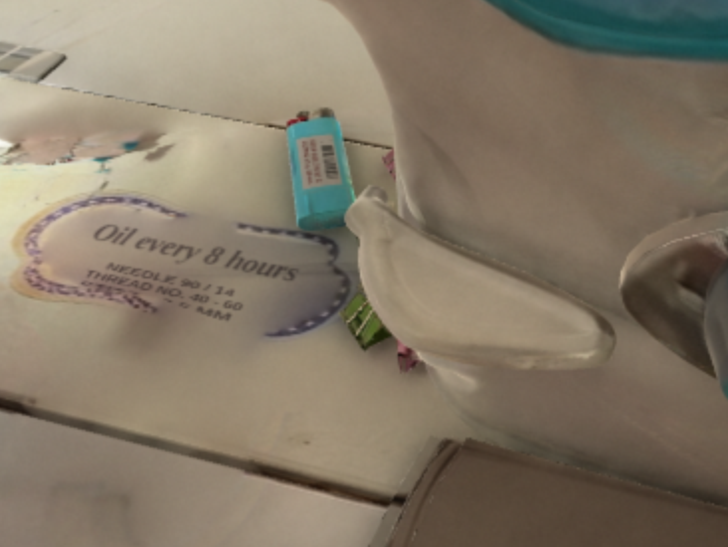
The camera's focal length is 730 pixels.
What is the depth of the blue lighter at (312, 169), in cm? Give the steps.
Physical span ≈ 2.6 cm
Opposite edges: (290, 172), (347, 165)
Apparent span = √((347 - 290)² + (172 - 165)²) = 57 px
Distance from the camera = focal length · physical span / apparent span = 730 · 2.6 / 57 = 33.3 cm
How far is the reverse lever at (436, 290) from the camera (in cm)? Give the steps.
Physical span ≈ 5.6 cm
Opposite edges: (360, 248), (572, 367)
Apparent span = √((572 - 360)² + (367 - 248)²) = 243 px
Distance from the camera = focal length · physical span / apparent span = 730 · 5.6 / 243 = 16.8 cm
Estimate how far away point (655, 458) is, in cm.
22.4
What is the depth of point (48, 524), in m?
0.222
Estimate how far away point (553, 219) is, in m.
0.167
